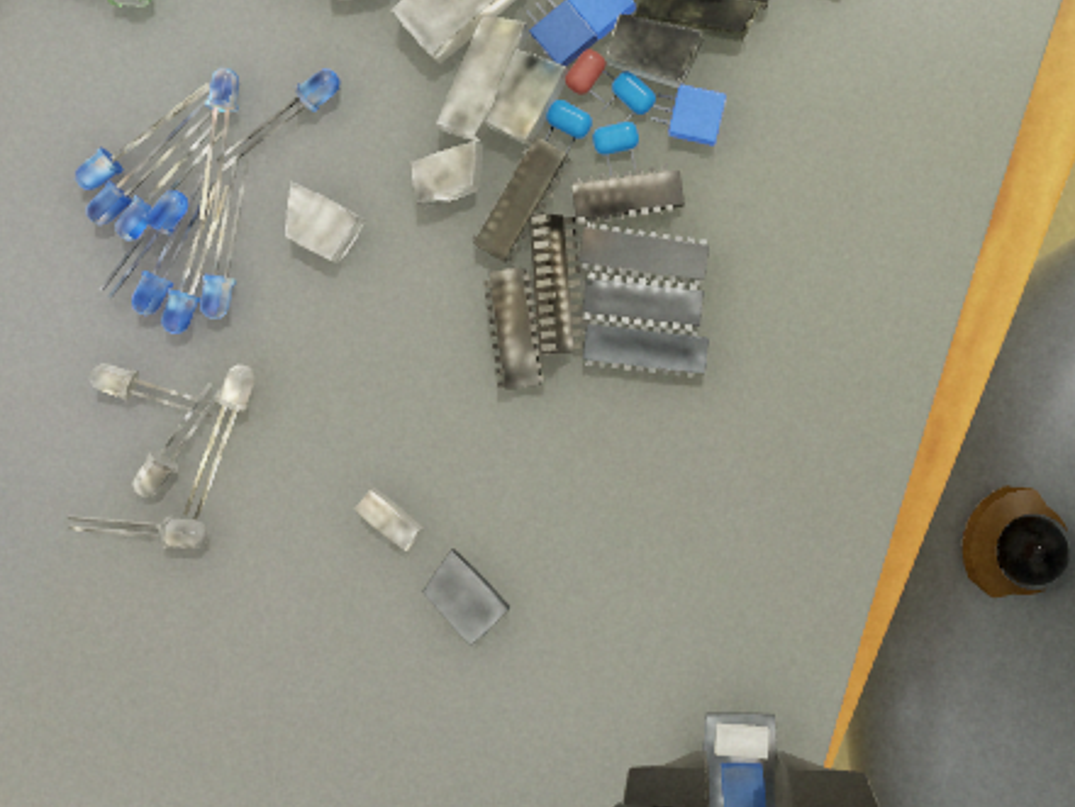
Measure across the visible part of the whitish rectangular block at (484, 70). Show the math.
Actual size ≈ 2.6 cm
Endpoints: (455, 135), (508, 19)
Size in pixels = √((508 - 455)² + (135 - 19)²) = 128 px
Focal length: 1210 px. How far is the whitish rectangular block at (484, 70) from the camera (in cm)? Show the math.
Depth = focal length · actual size / size in pixels = 1210 · 2.6 / 128 = 24.6 cm
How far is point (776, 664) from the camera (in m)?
0.242
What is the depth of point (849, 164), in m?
0.245
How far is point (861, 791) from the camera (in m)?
0.180
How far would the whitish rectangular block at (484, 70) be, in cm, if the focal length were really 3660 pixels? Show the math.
Depth = focal length · actual size / size in pixels = 3660 · 2.6 / 128 = 74.3 cm
